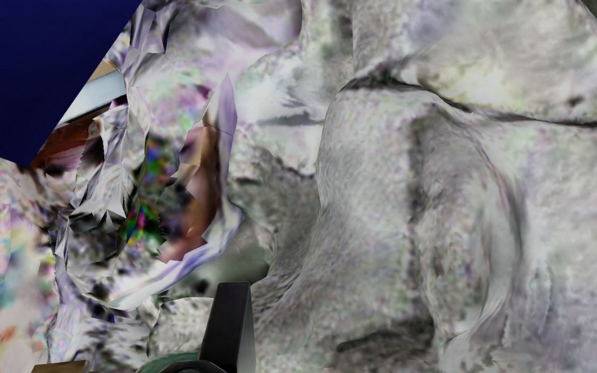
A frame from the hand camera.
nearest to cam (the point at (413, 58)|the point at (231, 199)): point at (413, 58)
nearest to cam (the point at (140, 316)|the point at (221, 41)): point at (221, 41)
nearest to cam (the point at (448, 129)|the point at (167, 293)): point at (448, 129)
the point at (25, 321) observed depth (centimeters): 22.9
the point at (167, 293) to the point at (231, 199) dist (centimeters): 3.6
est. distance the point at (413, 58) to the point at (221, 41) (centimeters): 5.3
